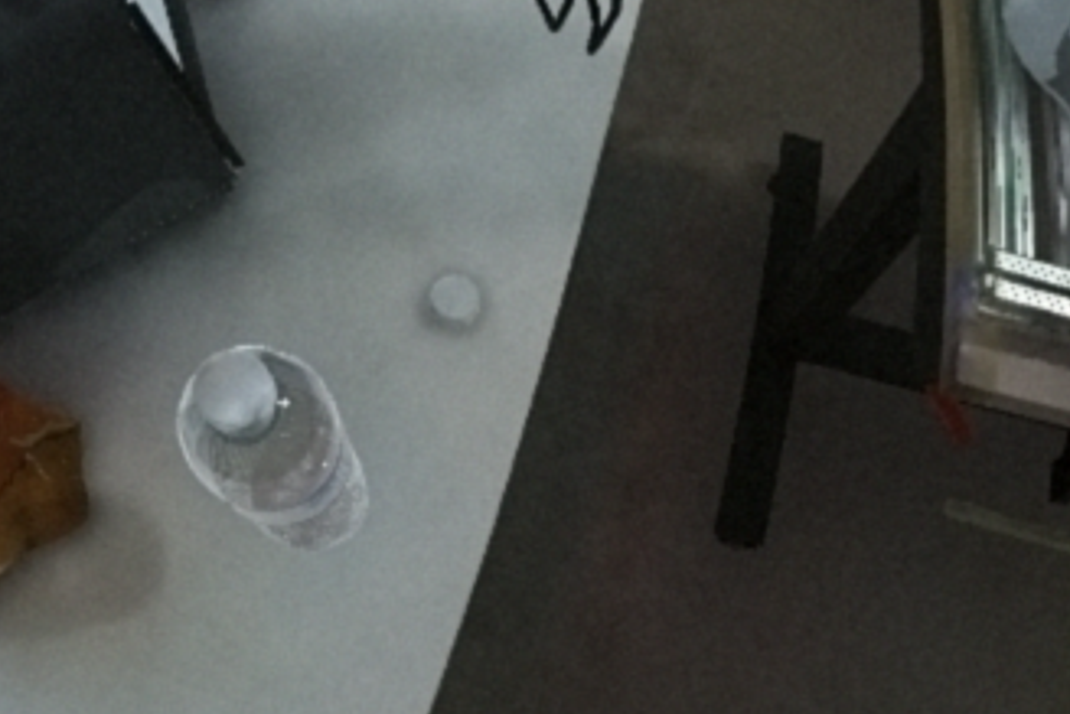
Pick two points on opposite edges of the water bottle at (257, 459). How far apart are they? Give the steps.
Physical size ≈ 5.7 cm
Endpoints: (207, 485), (338, 419)
Size in the image = √((338 − 207)² + (485 − 419)²) = 147 px
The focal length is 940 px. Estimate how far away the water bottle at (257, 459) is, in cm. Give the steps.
Distance from the camera = focal length × physical size ÷ size in the image = 940 × 5.7 ÷ 147 = 36.4 cm
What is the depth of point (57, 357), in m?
0.528
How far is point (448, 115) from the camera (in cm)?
59.6
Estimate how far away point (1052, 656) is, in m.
1.042
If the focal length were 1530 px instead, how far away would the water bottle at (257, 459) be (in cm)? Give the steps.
Distance from the camera = focal length × physical size ÷ size in the image = 1530 × 5.7 ÷ 147 = 59.3 cm
